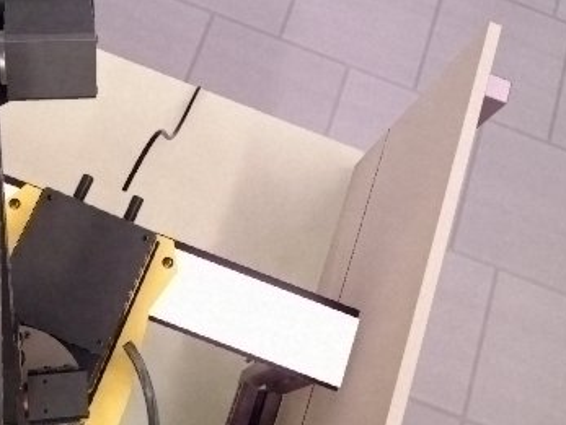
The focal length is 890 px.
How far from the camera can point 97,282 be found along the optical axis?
61.1cm

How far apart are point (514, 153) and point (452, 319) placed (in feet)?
1.274

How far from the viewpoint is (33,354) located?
0.555 m

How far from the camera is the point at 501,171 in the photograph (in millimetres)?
1874

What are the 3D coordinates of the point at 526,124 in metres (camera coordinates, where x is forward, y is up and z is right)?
(1.918, 0.189, 0.513)

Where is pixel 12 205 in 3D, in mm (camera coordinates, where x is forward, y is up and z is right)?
(654, 5, -204)

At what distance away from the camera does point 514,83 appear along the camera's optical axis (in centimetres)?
194.1

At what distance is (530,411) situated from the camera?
68.71 inches

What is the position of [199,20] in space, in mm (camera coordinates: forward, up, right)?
(1815, 401, -173)

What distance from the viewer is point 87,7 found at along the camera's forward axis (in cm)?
33.9

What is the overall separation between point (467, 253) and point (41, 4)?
1.547 m

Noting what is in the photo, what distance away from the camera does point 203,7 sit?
1.825 meters

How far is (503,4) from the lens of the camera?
199.3 centimetres

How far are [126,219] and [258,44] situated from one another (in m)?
1.243

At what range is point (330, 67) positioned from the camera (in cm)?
185.2
